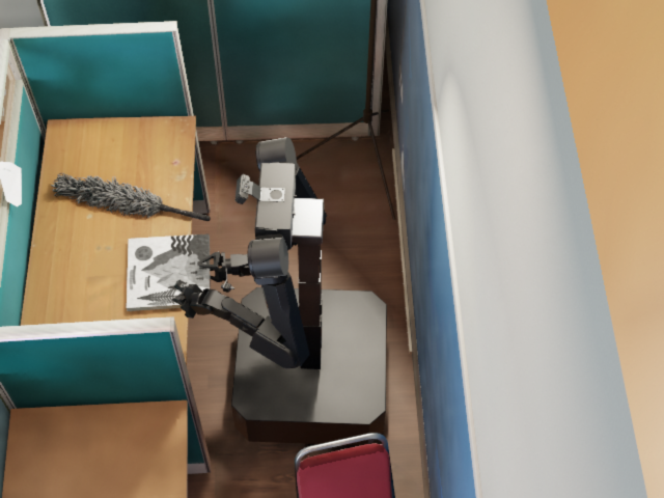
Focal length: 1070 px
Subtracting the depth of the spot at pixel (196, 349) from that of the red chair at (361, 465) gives -1.08 metres.
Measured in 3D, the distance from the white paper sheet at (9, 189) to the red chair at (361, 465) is 1.56 metres.
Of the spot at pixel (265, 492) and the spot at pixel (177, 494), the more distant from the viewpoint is the spot at pixel (265, 492).
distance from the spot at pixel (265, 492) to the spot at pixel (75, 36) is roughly 1.90 metres
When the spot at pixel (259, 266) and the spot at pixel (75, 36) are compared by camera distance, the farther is the spot at pixel (75, 36).
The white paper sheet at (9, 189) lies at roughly 3.77 metres from the camera.
